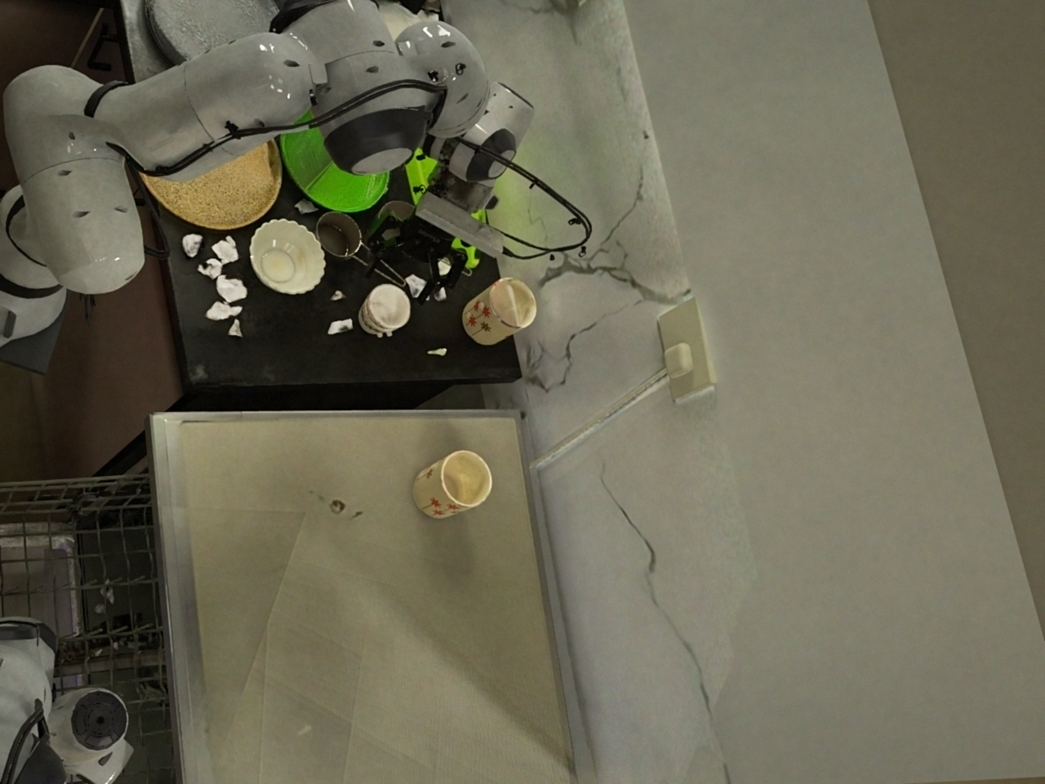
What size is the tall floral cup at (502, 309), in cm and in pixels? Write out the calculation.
Actual size: about 12.0 cm
Opposite edges: (467, 333), (530, 291)
Apparent size = sqrt((530 - 467)^2 + (333 - 291)^2) = 76 px
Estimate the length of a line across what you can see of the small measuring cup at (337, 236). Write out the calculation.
Actual size: about 7.6 cm
Opposite edges: (326, 213), (348, 259)
Apparent size = sqrt((348 - 326)^2 + (259 - 213)^2) = 51 px
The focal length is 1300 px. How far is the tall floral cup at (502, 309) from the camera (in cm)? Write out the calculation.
Distance = focal length * actual size / apparent size = 1300 * 12.0 / 76 = 205.3 cm
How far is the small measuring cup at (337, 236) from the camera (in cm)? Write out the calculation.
Distance = focal length * actual size / apparent size = 1300 * 7.6 / 51 = 193.7 cm
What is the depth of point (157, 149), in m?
1.326
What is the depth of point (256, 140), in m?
1.334
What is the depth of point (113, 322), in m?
2.075
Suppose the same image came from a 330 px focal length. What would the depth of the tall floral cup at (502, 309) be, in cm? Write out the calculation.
Distance = focal length * actual size / apparent size = 330 * 12.0 / 76 = 52.1 cm
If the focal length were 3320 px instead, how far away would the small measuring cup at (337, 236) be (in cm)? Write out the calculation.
Distance = focal length * actual size / apparent size = 3320 * 7.6 / 51 = 494.7 cm
